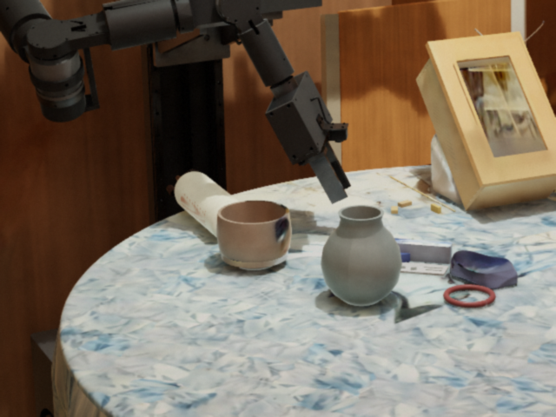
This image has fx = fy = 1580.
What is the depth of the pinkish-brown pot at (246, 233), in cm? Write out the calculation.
Real size ≈ 10.3 cm
Edge pixels: (216, 235), (291, 235)
Size in the image = 291 - 216 = 75 px
Depth = focal length × real size / size in the image = 1580 × 10.3 / 75 = 217.0 cm
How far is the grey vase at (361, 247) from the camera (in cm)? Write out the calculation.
Real size ≈ 13.1 cm
Edge pixels: (361, 205), (361, 305)
Size in the image = 305 - 205 = 100 px
Depth = focal length × real size / size in the image = 1580 × 13.1 / 100 = 207.0 cm
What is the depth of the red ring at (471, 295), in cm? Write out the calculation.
Real size ≈ 6.9 cm
Edge pixels: (443, 295), (496, 295)
Size in the image = 496 - 443 = 53 px
Depth = focal length × real size / size in the image = 1580 × 6.9 / 53 = 205.7 cm
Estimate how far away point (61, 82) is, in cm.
220.1
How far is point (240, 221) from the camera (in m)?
2.226
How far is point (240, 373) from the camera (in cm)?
186.5
